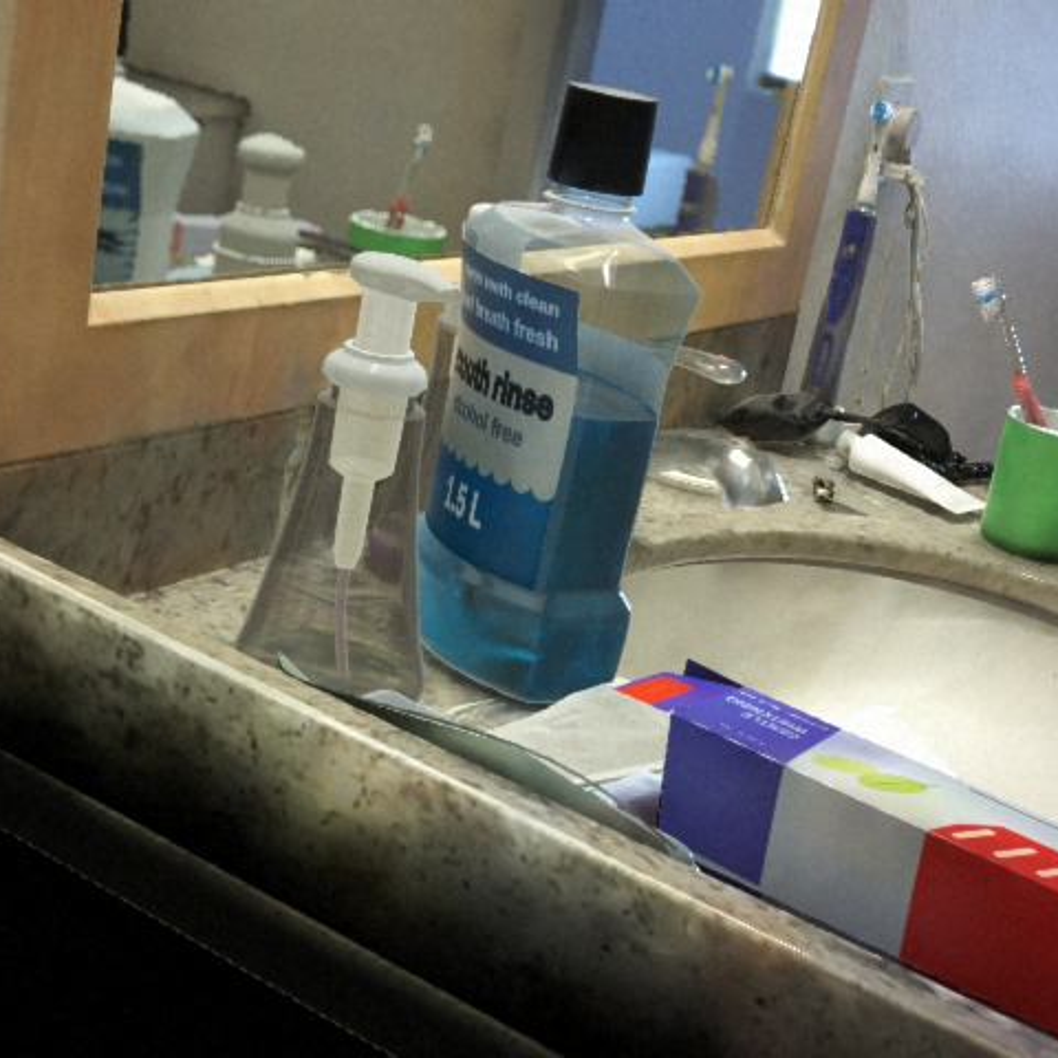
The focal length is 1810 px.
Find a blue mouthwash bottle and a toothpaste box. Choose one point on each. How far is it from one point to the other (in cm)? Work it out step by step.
Blue mouthwash bottle: at (541, 441), depth ≈ 78.4 cm
Toothpaste box: at (801, 845), depth ≈ 56.9 cm
Gap in the image plane ≈ 15.4 cm
Depth gap = 78.4 − 56.9 = 21.5 cm
Total distance = √(gap in the image plane² + depth gap²) = √(15.4² + 21.5²) = 26.4 cm
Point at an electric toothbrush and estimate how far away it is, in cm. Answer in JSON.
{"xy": [829, 371], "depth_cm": 133.7}
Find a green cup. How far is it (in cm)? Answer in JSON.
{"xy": [1052, 463], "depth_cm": 113.7}
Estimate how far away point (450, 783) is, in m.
0.567
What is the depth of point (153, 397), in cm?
81.6
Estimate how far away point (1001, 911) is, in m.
0.534
